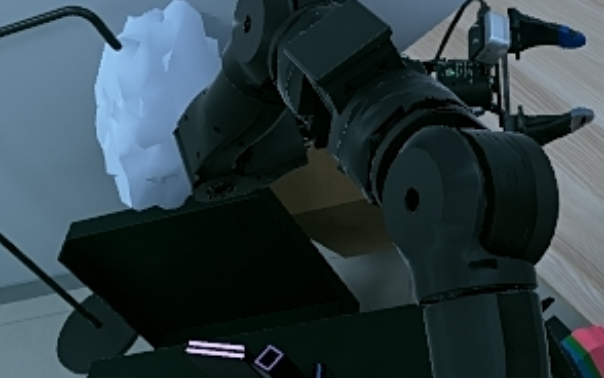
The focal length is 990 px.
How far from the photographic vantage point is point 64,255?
7.021 feet

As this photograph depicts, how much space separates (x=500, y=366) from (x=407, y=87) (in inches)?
8.29

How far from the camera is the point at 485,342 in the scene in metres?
0.596

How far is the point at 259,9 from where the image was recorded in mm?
851

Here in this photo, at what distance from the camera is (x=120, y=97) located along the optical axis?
1822 mm

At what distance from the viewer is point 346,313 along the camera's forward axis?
2206mm

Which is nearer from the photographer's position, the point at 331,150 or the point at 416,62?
the point at 331,150

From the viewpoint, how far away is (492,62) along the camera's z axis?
0.981 m

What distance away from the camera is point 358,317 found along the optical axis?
2.121m

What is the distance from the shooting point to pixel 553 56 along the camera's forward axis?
1408 mm

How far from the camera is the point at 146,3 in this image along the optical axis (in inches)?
79.07

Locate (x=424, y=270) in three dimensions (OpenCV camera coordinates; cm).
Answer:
(7.6, 5.1, 61.9)

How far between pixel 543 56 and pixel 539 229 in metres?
0.847

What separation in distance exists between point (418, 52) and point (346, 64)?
0.878m

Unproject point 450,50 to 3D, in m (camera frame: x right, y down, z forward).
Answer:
(0.232, -0.216, 1.527)

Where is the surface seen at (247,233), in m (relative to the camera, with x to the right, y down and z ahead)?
(-0.109, 0.089, 2.056)

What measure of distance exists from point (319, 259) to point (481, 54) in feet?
3.979

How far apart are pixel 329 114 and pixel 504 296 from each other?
0.257m

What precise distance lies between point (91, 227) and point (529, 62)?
108.9 centimetres
